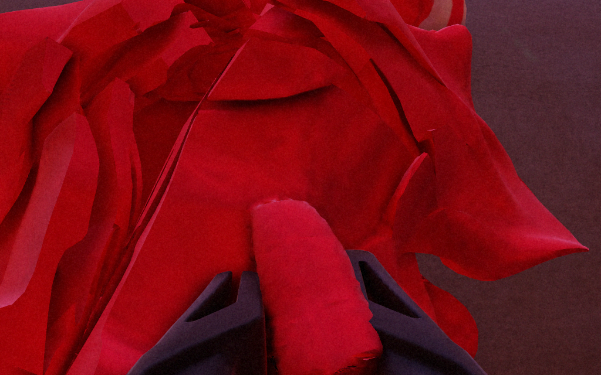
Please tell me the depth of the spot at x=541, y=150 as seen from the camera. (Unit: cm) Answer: It's roughly 36.8 centimetres from the lens.
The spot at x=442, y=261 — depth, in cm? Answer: The spot at x=442, y=261 sits about 13.7 centimetres away.
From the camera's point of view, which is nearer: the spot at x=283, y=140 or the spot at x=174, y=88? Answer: The spot at x=283, y=140 is closest.
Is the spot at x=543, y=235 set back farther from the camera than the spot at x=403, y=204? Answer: Yes
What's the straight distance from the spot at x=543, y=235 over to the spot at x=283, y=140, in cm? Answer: 7.8 centimetres
